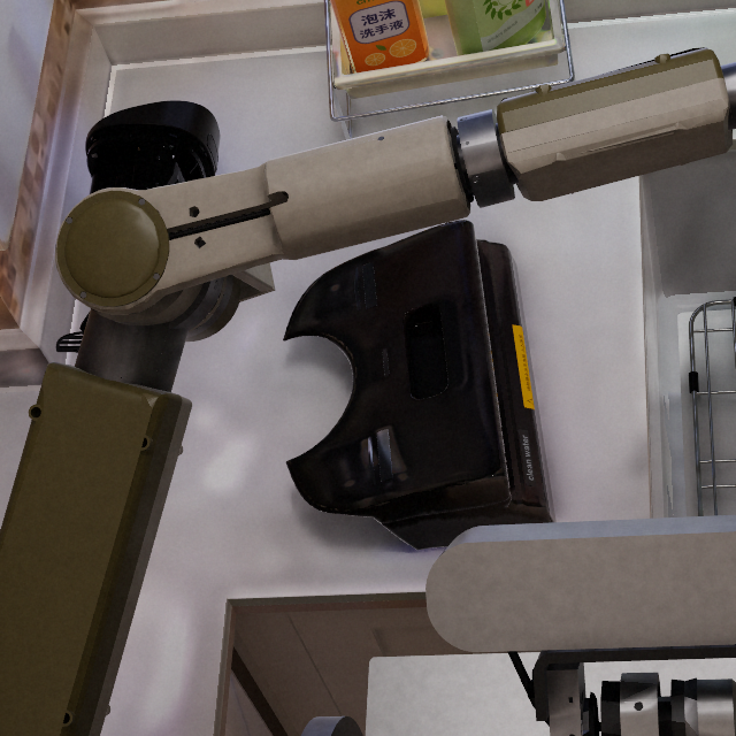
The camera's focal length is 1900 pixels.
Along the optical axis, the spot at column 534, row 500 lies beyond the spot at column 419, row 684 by sixty-one centimetres.
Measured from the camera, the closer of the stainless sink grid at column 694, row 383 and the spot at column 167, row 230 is the spot at column 167, row 230.
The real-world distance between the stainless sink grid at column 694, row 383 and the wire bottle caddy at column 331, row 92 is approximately forty-five centimetres.
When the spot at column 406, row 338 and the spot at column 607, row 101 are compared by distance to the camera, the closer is the spot at column 607, row 101.
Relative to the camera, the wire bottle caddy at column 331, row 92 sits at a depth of one hundred sixty-seven centimetres.
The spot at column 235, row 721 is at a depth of one hundred sixty centimetres.
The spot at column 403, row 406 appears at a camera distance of one hundred fifty-one centimetres.
